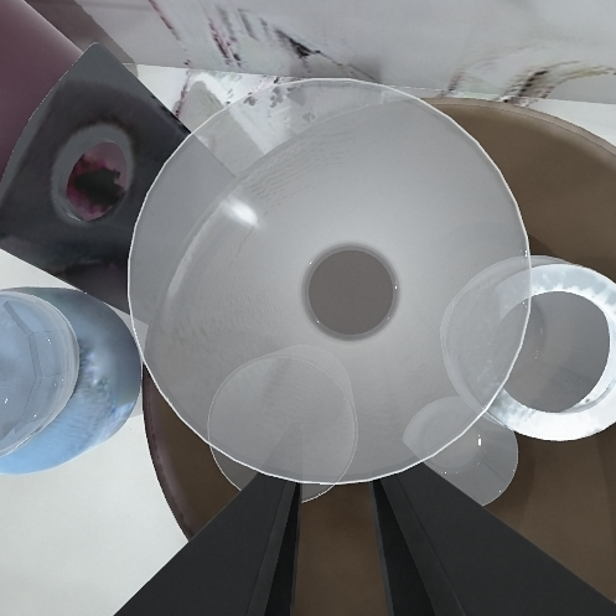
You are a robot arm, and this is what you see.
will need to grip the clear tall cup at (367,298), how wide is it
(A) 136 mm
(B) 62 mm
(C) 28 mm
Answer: (B)
